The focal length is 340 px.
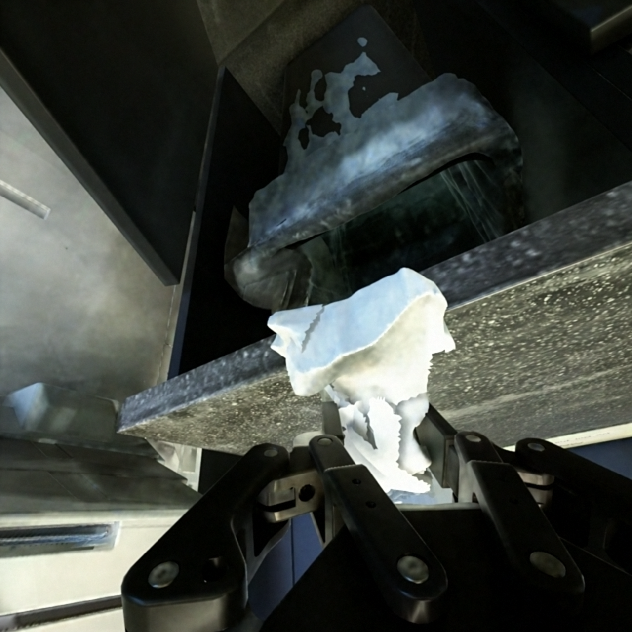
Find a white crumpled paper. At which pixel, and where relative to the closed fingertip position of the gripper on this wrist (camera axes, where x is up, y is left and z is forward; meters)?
(391,317), offset (0.049, 0.000, -0.040)

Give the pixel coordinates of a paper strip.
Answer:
(567, 443)

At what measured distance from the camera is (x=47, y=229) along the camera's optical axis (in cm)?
67.8

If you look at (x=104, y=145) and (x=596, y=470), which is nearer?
(x=596, y=470)

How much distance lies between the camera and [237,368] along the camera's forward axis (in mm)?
274

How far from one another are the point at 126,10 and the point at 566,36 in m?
0.454

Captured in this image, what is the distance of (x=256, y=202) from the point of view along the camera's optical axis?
49.3 centimetres

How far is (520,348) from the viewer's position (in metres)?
0.248

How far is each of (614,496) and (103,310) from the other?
0.820 metres

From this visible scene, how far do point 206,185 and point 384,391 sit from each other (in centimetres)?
53.0

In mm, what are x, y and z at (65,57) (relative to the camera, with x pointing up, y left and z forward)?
(214, 207, 282)

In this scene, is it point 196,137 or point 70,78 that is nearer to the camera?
point 70,78

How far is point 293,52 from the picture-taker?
0.807 m

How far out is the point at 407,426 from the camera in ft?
0.474

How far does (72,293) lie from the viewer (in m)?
0.674

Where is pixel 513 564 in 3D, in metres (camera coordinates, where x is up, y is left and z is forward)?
(-0.047, -0.037, 0.064)

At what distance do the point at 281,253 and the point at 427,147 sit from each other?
8.32 inches

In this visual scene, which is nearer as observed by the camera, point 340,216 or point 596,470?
point 596,470

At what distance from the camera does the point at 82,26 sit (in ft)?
1.016
